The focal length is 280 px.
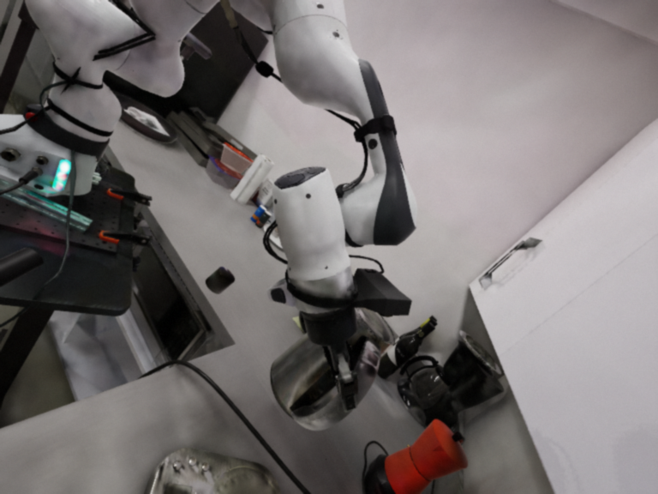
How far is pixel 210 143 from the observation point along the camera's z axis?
1574 millimetres

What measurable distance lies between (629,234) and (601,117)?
1.186m

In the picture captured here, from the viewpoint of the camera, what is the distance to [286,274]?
1.239ft

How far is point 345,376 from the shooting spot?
1.156 ft

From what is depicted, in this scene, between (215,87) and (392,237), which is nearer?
(392,237)

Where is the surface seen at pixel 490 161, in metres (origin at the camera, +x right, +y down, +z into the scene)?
(0.695, -0.367, 1.197)

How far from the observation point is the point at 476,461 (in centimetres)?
80.4

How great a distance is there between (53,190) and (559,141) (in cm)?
160.8

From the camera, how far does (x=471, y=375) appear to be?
0.992 meters

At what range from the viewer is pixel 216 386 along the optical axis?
552mm

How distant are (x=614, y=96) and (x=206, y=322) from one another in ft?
5.448

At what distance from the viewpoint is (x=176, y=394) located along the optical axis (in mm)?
536

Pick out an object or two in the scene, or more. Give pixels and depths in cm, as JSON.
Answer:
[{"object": "glass coffee jug", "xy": [427, 385], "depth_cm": 106.9}, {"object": "red moka pot", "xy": [415, 471], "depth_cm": 64.1}, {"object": "paper towel roll", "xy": [255, 171], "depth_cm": 144.6}, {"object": "black coffee maker", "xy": [461, 370], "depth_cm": 103.6}, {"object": "food container", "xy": [230, 182], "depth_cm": 153.0}, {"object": "white cabinet panel", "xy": [632, 189], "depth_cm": 38.5}]

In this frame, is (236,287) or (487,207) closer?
(236,287)

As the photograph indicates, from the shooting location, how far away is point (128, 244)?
28.12 inches

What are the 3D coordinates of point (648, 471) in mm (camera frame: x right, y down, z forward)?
(97, 68, 85)

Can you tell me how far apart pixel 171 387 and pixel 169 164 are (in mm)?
1083

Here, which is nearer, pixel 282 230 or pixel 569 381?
pixel 569 381
